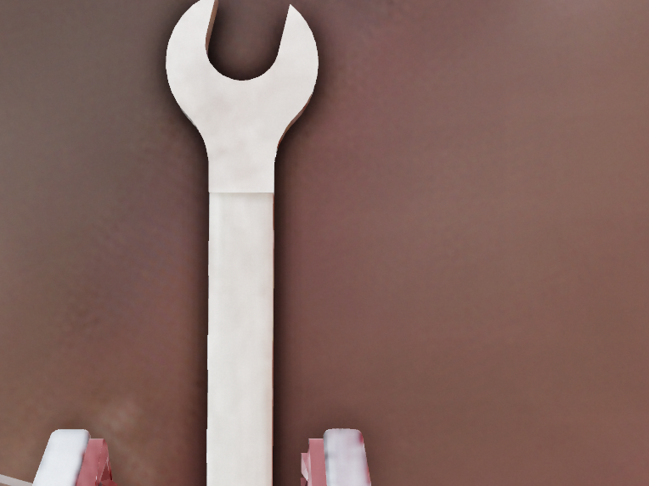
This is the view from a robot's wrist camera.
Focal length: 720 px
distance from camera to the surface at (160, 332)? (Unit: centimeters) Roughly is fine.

14 cm

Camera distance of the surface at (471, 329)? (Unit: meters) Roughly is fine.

0.14 m

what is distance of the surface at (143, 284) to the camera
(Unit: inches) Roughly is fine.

5 in

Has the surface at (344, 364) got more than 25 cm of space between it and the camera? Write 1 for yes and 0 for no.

0

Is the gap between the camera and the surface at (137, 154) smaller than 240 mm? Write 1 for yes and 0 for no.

1

